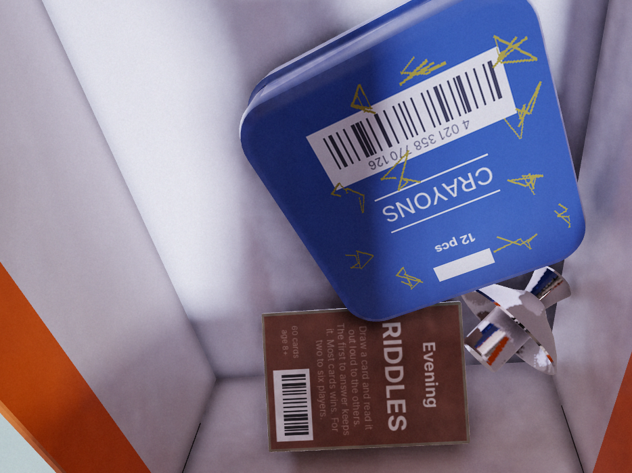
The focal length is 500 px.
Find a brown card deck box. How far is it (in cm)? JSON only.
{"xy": [315, 353], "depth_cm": 13.8}
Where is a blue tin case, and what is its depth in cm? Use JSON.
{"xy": [416, 0], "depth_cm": 9.5}
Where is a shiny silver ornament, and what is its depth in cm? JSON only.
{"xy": [497, 338], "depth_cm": 13.8}
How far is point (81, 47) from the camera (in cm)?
11.2
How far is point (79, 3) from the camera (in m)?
0.106
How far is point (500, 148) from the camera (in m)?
0.099
